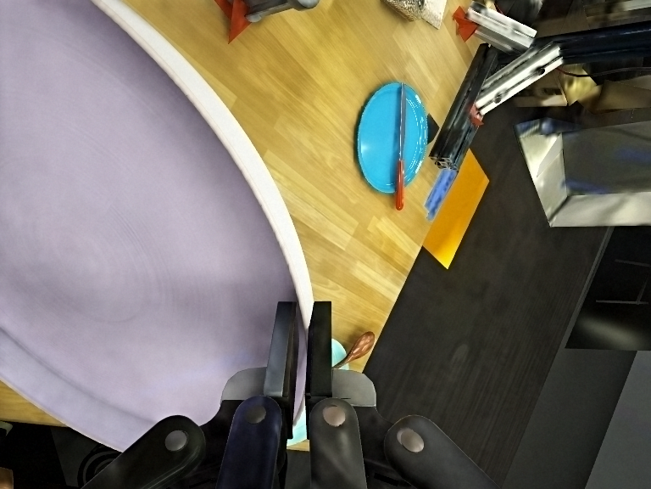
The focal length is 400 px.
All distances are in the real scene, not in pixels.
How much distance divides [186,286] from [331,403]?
90mm

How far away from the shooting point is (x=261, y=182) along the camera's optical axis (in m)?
0.111

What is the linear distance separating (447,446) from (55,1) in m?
0.164

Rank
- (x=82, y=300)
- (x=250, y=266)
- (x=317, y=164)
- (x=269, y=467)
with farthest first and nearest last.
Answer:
(x=317, y=164), (x=82, y=300), (x=250, y=266), (x=269, y=467)

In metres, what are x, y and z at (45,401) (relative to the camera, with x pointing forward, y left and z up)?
(0.244, 0.169, -0.094)

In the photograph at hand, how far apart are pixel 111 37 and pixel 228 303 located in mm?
98

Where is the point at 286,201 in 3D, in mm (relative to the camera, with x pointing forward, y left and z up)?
(564, 54, 60)

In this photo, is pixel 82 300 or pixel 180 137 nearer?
pixel 180 137

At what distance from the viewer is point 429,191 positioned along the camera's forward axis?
780 mm

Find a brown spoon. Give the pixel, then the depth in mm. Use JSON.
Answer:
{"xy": [358, 346], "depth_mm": 695}

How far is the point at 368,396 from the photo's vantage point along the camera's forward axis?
0.109m

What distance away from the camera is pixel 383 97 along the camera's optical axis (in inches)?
25.11

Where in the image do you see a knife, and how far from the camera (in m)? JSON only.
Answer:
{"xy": [398, 201], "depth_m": 0.694}

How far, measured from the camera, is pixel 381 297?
2.482 feet

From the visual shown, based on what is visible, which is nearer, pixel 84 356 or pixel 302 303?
pixel 302 303

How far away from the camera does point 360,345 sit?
0.697 meters

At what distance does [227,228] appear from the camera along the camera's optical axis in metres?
0.143

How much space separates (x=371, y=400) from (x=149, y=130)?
0.109m

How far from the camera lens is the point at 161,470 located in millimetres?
89
